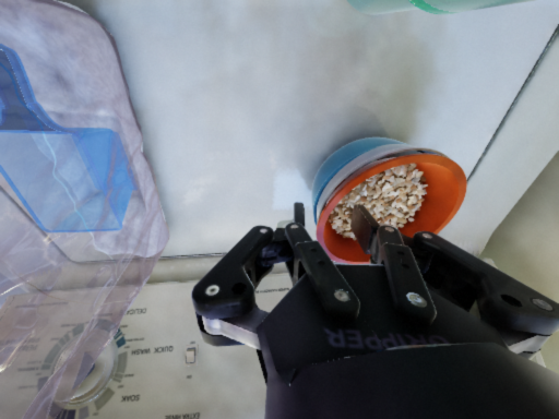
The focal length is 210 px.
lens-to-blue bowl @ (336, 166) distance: 17.1cm.
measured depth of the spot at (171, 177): 20.7cm.
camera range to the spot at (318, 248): 9.9cm.
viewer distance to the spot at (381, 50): 15.8cm.
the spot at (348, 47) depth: 15.5cm.
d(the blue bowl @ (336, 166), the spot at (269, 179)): 7.4cm.
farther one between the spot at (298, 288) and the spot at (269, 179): The spot at (269, 179).
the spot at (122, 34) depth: 14.2cm.
